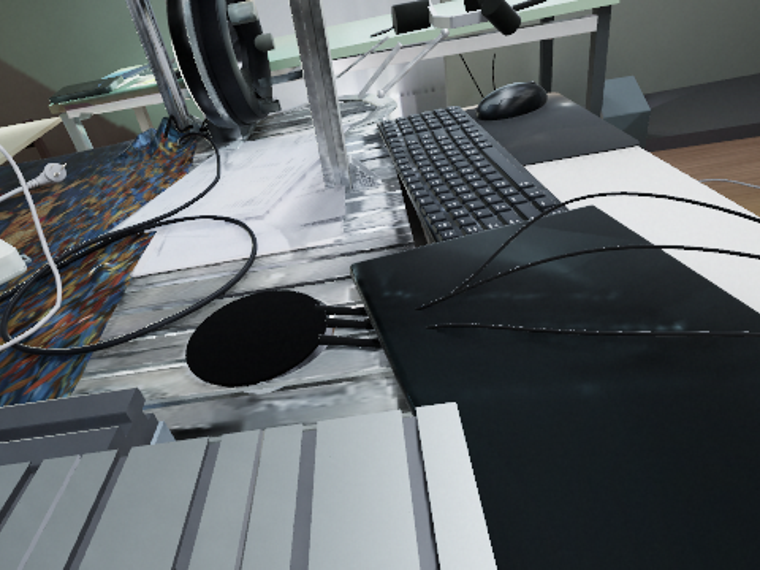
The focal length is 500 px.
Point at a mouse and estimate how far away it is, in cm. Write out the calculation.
Position in the image: (516, 98)
Opposite edges: (476, 109), (546, 92)
Apparent size = sqrt((546 - 476)^2 + (109 - 92)^2) = 72 px
Actual size: about 10.4 cm
Depth = focal length * actual size / apparent size = 500 * 10.4 / 72 = 72.2 cm
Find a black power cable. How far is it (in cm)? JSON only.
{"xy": [206, 301], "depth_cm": 42.3}
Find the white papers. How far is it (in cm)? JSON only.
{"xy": [281, 222], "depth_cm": 53.1}
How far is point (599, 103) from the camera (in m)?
1.621
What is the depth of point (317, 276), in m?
0.436
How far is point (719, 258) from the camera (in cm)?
37.6
